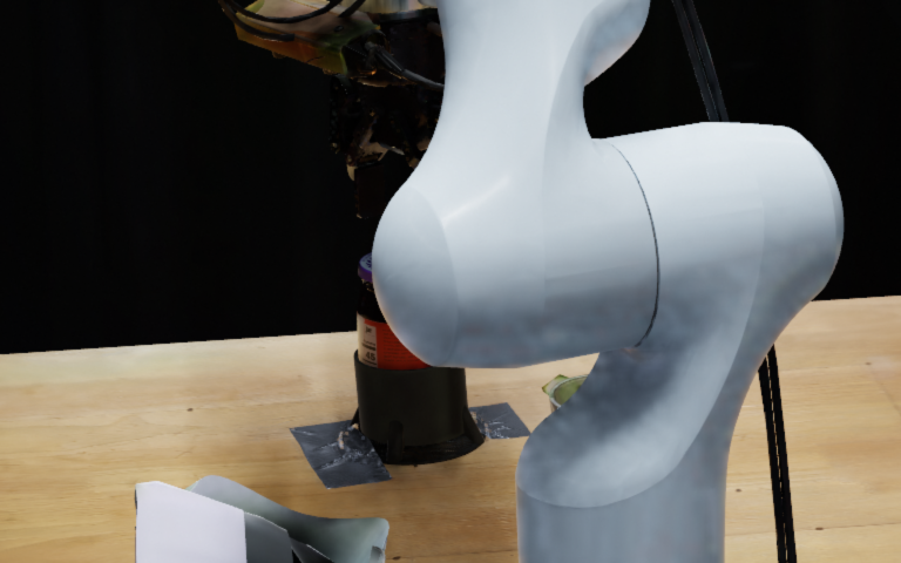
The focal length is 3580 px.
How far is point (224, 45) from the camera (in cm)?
298.8
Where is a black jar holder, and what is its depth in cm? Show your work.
Position in the image: (408, 406)
Opposite edges: (358, 406), (471, 414)
Apparent size = √((471 - 358)² + (414 - 406)²) = 113 px
Real size ≈ 8.2 cm
Depth = focal length × real size / apparent size = 3580 × 8.2 / 113 = 259.8 cm
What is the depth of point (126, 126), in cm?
302.8
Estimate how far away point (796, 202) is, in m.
1.844
